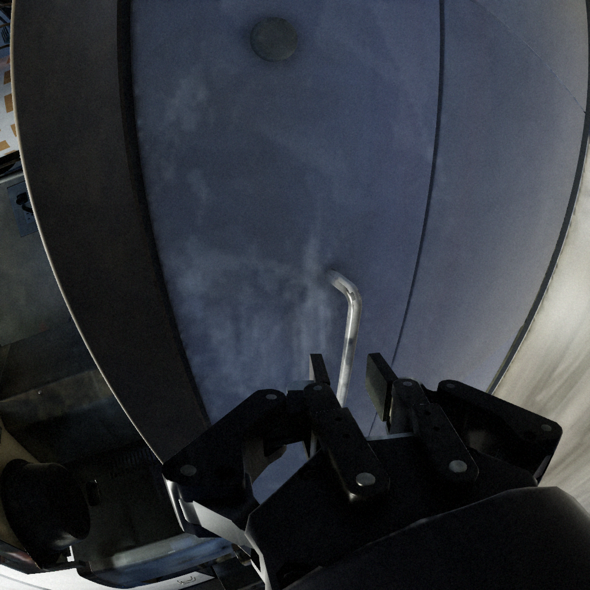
Q: Of pixel (x=425, y=128) and pixel (x=124, y=321), which one is farther from the camera?
A: Pixel (x=425, y=128).
Q: Is it the case that pixel (x=280, y=19) is closer to the camera than pixel (x=357, y=484)? Return a boolean.
A: False
Q: Need depth of pixel (x=372, y=367) from the camera. Give it in inches.
A: ~6.0 in.
Q: camera to pixel (x=488, y=241) distance pls
Give it in inches.
A: ~10.3 in.
Q: How far is pixel (x=127, y=261) located from pixel (x=425, y=128) (inches)?
A: ~6.8 in.
